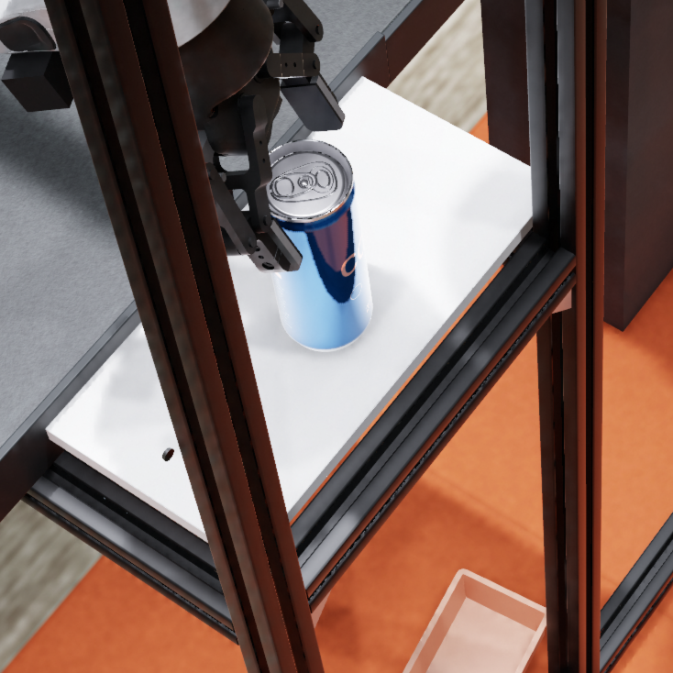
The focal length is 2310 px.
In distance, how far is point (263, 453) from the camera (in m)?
1.093

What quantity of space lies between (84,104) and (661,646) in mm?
1182

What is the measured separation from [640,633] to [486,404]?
0.257m

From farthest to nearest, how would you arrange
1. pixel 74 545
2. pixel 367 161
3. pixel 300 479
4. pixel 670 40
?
pixel 74 545 → pixel 670 40 → pixel 367 161 → pixel 300 479

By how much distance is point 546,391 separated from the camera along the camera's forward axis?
148.5 centimetres

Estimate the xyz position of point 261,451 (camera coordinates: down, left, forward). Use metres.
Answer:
(0.054, 0.035, 1.090)

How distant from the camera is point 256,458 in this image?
3.581ft

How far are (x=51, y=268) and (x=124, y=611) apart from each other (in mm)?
714

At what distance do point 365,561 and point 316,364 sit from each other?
729mm

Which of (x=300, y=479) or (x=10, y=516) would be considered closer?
(x=300, y=479)

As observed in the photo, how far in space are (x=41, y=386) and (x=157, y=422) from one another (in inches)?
2.72

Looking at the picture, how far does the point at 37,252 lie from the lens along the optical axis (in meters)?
1.339

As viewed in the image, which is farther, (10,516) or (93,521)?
(10,516)

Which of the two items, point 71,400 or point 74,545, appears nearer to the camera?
point 71,400

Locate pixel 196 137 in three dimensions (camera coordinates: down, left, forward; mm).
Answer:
(-76, 54, 889)

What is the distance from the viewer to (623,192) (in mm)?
1908

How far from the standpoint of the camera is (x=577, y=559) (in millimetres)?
1661

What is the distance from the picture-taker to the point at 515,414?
6.752 ft

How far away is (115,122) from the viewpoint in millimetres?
852

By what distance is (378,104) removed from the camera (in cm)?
138.1

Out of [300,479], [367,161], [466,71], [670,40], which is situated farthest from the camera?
[466,71]

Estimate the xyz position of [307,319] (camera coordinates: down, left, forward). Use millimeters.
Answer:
(-9, 16, 1259)

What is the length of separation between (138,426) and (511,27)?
67.2cm
